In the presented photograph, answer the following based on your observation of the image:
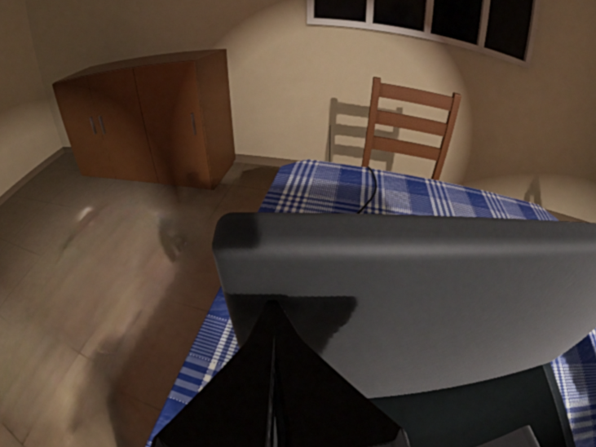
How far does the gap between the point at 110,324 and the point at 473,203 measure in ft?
4.980

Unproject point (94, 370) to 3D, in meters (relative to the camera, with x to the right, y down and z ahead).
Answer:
(-0.857, 0.632, 0.990)

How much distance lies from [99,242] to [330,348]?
6.235 feet

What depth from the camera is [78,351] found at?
1043 millimetres

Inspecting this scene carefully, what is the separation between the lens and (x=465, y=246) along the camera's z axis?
0.096 meters

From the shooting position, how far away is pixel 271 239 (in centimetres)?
9.3

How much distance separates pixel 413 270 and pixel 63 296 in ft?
5.822

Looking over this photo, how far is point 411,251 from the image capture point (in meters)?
0.095

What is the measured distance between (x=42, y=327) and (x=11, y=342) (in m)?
0.232

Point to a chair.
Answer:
(400, 148)

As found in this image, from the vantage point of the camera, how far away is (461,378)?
0.219 meters

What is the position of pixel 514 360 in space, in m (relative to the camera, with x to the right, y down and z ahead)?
(0.193, 0.116, 0.203)

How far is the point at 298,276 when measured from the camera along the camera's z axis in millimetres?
100

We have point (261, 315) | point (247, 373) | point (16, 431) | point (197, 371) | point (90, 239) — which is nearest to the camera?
point (247, 373)

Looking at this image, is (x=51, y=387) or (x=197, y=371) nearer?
(x=197, y=371)

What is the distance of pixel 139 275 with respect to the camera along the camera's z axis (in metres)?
1.425

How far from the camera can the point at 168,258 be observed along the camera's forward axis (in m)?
1.532

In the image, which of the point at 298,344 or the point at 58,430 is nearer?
the point at 298,344
